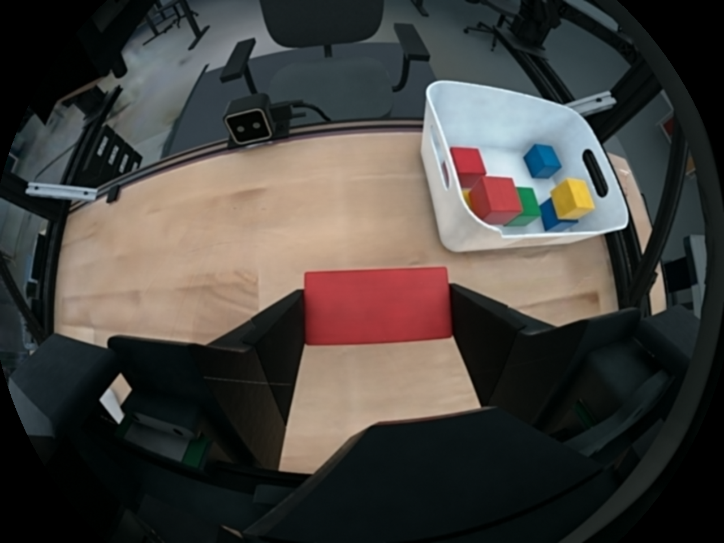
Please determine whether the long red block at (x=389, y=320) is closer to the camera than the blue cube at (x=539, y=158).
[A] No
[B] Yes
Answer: [B] Yes
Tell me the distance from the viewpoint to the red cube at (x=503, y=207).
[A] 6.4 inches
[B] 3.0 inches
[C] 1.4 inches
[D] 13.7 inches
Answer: [A] 6.4 inches
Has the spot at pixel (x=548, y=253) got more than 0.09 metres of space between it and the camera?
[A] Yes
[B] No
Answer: [A] Yes
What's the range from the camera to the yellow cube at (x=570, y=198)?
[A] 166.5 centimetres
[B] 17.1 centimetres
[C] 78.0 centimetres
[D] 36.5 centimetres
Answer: [B] 17.1 centimetres
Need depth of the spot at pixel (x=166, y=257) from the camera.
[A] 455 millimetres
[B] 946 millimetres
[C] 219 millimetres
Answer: [C] 219 millimetres
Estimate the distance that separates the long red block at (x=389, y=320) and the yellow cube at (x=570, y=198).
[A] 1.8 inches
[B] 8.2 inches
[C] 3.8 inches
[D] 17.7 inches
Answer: [B] 8.2 inches
